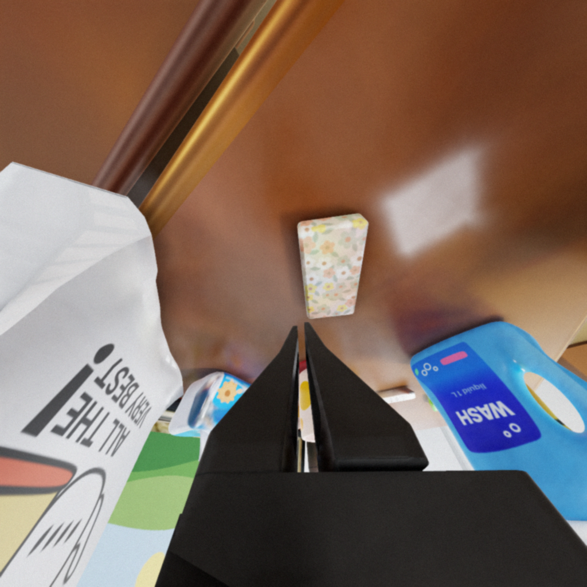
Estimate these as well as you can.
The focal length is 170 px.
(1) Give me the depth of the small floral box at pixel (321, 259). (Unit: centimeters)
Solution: 14.8 centimeters
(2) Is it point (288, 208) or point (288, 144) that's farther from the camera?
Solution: point (288, 208)
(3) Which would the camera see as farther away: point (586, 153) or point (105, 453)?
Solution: point (105, 453)
